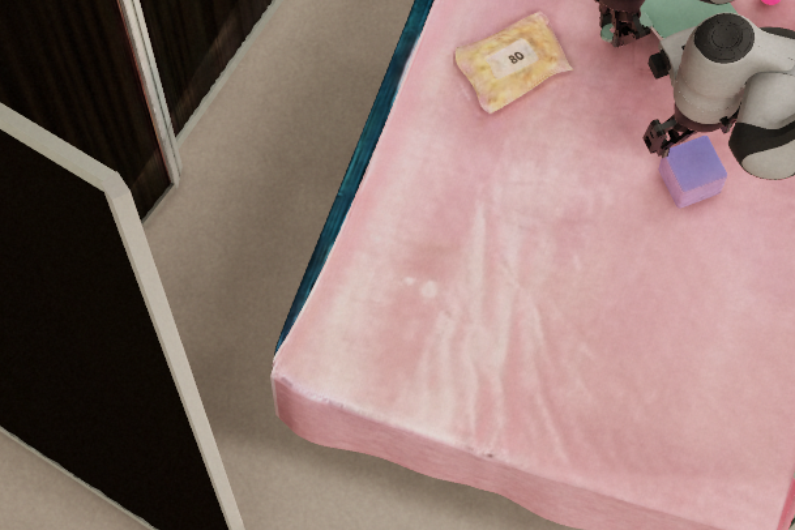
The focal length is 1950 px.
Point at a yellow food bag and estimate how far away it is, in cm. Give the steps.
Location: (508, 59)
Edges: (470, 82), (557, 40)
Span in pixels = √((557 − 470)² + (82 − 40)²) = 97 px
True span ≈ 14.4 cm
Distance = focal length × true span / span in pixels = 1950 × 14.4 / 97 = 289.5 cm
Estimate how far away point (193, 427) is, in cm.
236.8
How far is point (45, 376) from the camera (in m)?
2.772
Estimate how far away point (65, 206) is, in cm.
190.7
